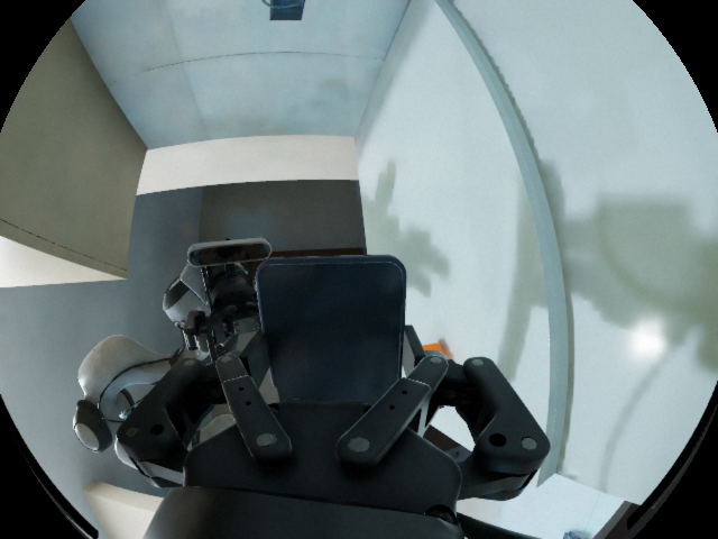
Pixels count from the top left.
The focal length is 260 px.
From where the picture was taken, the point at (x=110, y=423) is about 31.3 centimetres away.
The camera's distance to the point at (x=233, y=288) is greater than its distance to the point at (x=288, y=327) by 18.9 centimetres.
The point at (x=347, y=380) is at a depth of 14.8 centimetres.
